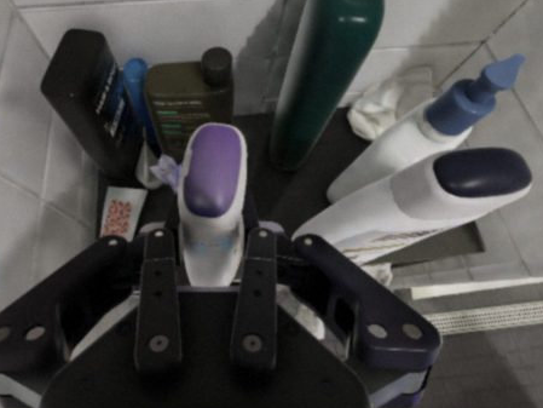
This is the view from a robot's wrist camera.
> What distance is the white tube at (114, 220) from the camera at?
12.5 in.
> Need depth of the white lotion bottle at (204, 174) from the camera.
5.0 in.
> From where this photo was taken, how far away is the black shower gel bottle at (116, 139)?
11.2 in.
> please estimate depth for point (250, 262)
4.5 in.
